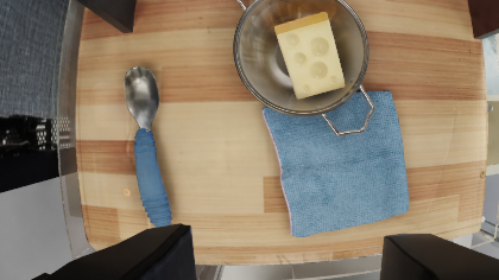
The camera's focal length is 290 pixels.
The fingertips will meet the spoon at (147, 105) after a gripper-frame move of 116 mm to the left, 54 mm up and 144 mm forward.
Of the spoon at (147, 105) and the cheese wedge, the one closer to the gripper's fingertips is the cheese wedge.
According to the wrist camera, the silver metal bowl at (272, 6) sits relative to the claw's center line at 128 mm up.
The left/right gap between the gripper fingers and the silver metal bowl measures 16 mm to the left.
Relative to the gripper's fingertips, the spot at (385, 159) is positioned 74 mm to the right, 11 mm up and 156 mm forward.
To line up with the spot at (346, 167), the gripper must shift right.
